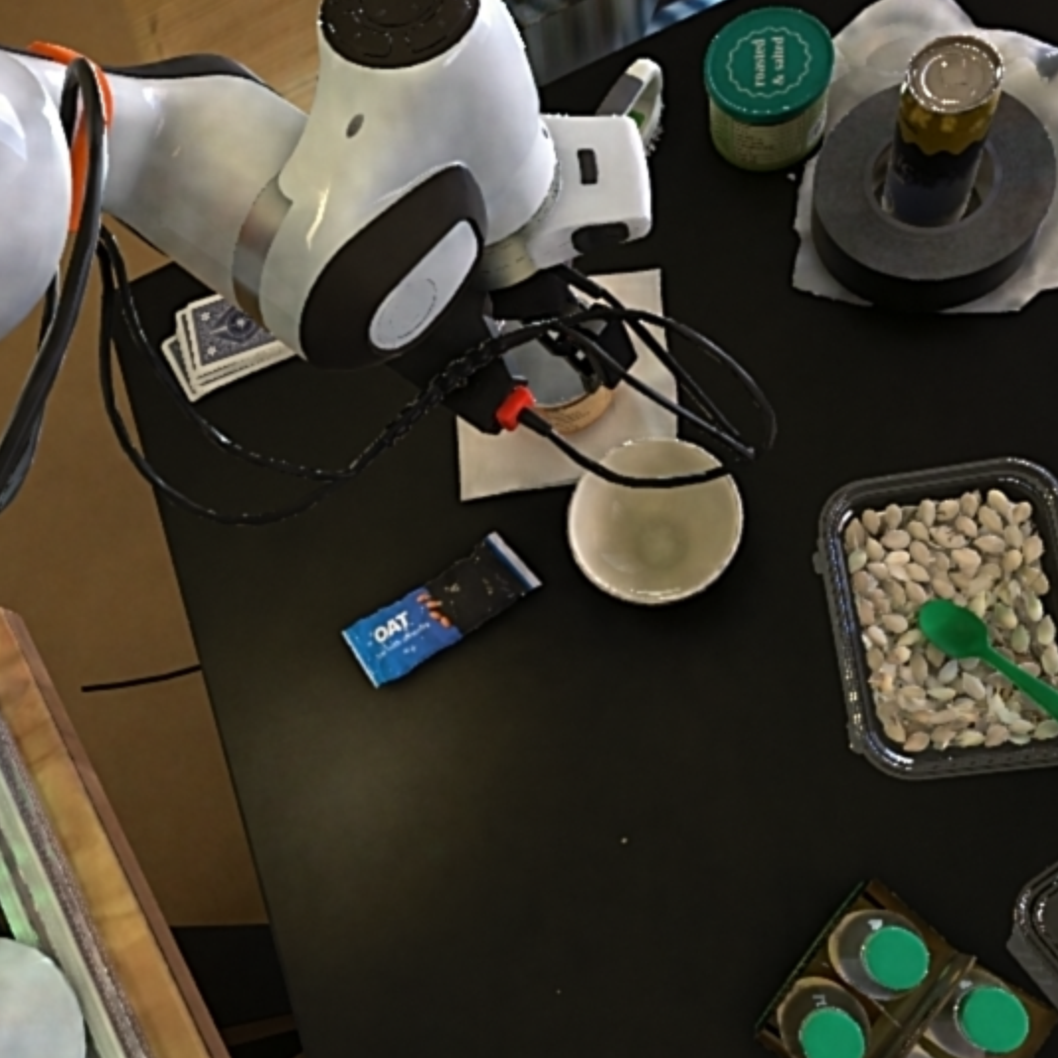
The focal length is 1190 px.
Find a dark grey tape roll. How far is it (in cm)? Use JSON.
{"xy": [863, 135], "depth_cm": 83.0}
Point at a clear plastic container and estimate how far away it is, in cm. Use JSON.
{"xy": [867, 722], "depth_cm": 72.1}
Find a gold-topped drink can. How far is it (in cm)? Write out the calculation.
Pixel: (950, 135)
Opposite edges: (895, 117), (984, 142)
Apparent span = sqrt((984 - 895)^2 + (142 - 117)^2) = 92 px
Actual span: about 5.7 cm
Distance from the camera = focal length * actual span / apparent span = 1190 * 5.7 / 92 = 73.7 cm
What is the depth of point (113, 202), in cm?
55.3
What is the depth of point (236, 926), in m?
1.06
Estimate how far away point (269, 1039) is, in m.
1.45
